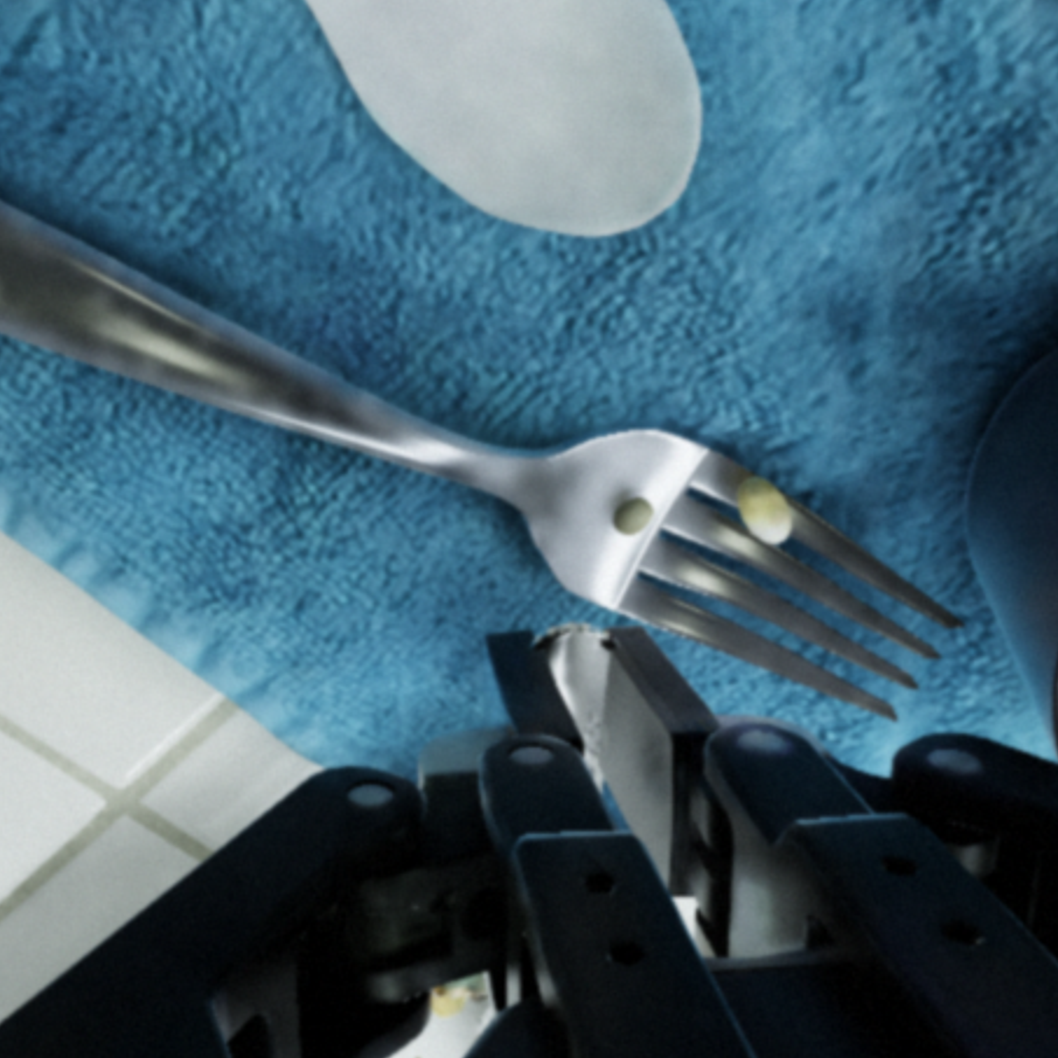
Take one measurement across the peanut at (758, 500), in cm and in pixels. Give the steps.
Actual size ≈ 1.0 cm
Endpoints: (748, 479), (779, 541)
Size in pixels = √((779 - 748)² + (541 - 479)²) = 69 px
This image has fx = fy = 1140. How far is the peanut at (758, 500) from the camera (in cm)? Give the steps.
Depth = focal length · actual size / size in pixels = 1140 · 1.0 / 69 = 16.5 cm
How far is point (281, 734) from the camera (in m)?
0.191
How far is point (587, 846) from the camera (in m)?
0.099
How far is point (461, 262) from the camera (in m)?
0.158
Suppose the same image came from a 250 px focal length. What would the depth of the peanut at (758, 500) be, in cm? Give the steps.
Depth = focal length · actual size / size in pixels = 250 · 1.0 / 69 = 3.6 cm
